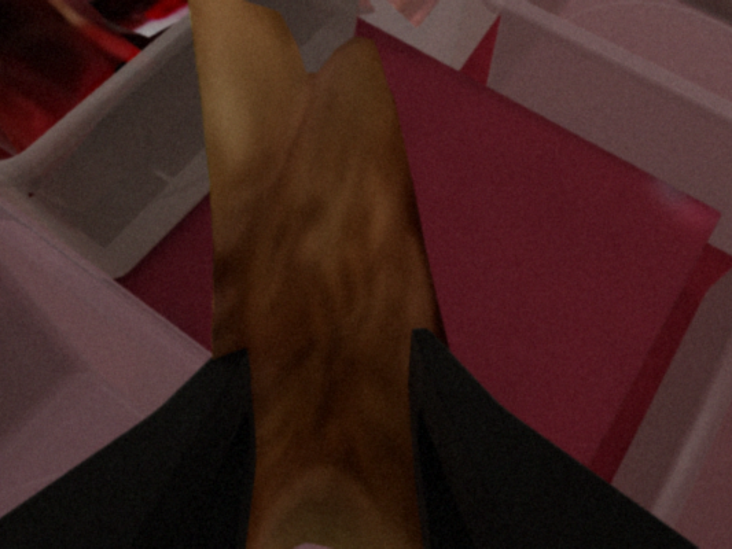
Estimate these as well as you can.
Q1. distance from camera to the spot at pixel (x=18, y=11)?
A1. That's 11.4 inches.

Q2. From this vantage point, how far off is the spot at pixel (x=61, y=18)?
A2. Around 11.4 inches.

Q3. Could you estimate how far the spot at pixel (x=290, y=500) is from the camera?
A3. The depth is 5.1 inches.

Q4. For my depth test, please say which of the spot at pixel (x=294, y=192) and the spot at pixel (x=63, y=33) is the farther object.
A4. the spot at pixel (x=63, y=33)

